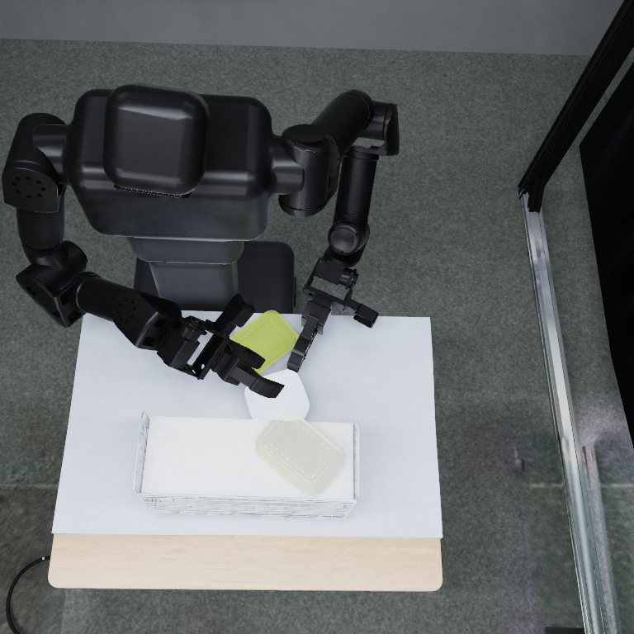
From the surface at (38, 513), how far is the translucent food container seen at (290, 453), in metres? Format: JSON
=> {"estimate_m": 1.12}
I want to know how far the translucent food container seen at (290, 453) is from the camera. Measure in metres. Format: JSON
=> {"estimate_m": 1.31}
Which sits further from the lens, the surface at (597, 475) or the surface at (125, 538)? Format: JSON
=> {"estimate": "surface at (597, 475)"}
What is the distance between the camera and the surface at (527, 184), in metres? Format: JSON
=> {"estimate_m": 2.56}
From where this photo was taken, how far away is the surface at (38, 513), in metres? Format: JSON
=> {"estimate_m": 2.09}
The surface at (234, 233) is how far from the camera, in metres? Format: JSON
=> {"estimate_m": 1.33}
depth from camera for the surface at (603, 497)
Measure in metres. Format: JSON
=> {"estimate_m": 2.22}
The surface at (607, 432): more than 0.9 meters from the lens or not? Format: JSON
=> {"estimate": true}
